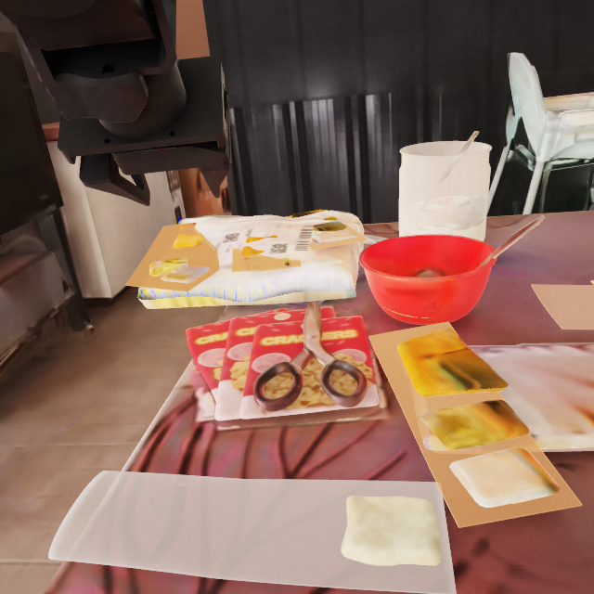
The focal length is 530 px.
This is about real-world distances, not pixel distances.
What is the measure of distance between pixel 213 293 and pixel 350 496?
0.269 m

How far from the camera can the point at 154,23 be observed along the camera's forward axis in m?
0.266

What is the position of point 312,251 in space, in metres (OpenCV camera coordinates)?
(0.014, -0.042, 0.489)

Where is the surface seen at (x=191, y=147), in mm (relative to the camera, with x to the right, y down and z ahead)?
(-66, -94, 331)

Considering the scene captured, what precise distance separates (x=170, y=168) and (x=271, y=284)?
0.155 meters

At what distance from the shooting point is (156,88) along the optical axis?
29.6 cm

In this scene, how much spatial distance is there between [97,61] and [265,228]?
284 millimetres

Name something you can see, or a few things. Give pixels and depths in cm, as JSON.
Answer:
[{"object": "translucent plastic strip", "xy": [103, 523], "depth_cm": 23.4}, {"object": "flat tan packaging", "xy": [567, 307], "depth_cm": 27.5}, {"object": "red pouch", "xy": [226, 402], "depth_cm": 32.8}]

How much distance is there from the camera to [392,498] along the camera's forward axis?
0.782 feet

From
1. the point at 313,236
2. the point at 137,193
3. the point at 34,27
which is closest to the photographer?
the point at 34,27

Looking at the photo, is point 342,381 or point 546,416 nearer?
point 546,416

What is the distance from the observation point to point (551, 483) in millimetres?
226

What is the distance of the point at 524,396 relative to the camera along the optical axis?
0.963 feet

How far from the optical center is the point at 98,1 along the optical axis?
9.00 inches

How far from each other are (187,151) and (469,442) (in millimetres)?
235

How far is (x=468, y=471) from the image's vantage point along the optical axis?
0.772ft

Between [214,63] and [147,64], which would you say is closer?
[147,64]

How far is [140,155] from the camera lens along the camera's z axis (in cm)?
32.9
